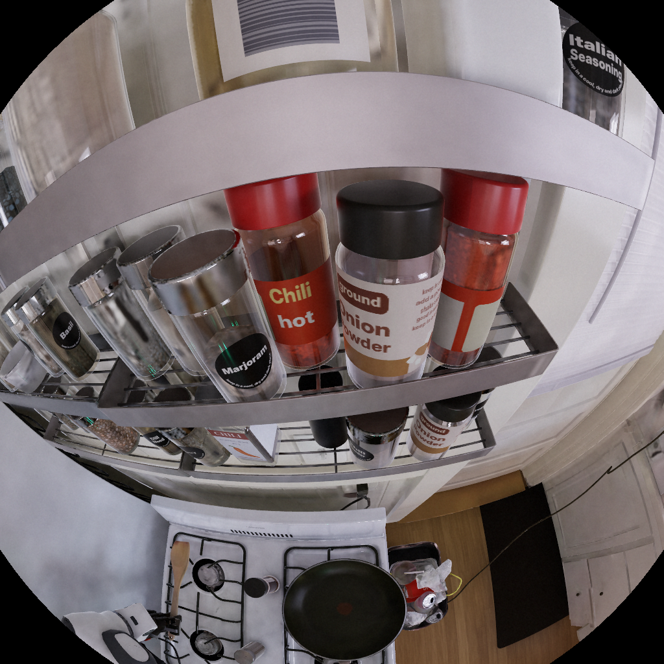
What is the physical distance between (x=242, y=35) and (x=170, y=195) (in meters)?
0.05

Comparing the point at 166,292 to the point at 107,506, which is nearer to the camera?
the point at 166,292

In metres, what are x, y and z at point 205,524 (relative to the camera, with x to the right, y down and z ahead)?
(-0.328, 0.499, 0.532)

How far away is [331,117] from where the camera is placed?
0.159 ft

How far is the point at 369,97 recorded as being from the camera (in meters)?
0.04

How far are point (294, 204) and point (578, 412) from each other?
49.33 inches

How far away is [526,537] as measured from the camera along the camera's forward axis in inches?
39.20

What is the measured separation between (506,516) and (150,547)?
5.763 ft

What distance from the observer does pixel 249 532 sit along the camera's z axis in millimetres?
532

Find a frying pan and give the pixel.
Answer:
[357, 613]

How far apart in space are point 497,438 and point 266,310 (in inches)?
36.48

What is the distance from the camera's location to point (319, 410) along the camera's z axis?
0.469 feet

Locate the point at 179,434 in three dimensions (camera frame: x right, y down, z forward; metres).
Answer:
(-0.122, 0.082, 0.184)

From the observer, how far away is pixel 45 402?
145 mm

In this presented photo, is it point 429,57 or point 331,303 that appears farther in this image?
point 331,303

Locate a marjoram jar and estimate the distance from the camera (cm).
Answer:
[233, 332], 10.6 cm

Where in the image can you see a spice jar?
(392,328)

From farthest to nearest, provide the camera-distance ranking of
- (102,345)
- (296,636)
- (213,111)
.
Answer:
1. (296,636)
2. (102,345)
3. (213,111)

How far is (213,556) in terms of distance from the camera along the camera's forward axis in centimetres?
51.6

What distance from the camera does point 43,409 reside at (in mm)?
157

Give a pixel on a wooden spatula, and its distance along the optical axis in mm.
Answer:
[183, 555], 469 mm
